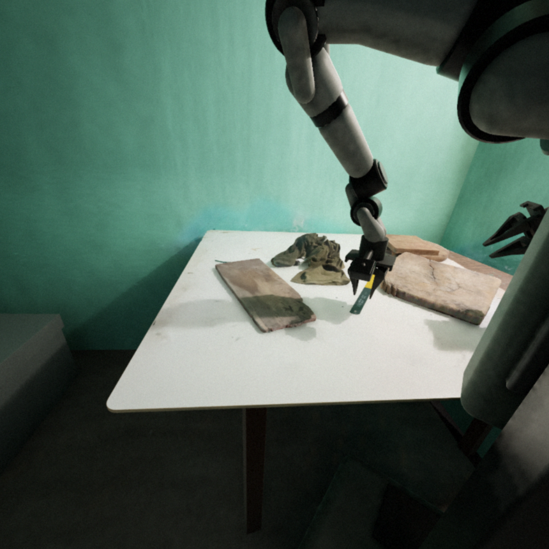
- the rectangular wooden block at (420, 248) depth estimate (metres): 0.974
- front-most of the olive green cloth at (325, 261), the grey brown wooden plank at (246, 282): grey brown wooden plank
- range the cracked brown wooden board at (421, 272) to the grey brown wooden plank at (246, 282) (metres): 0.517
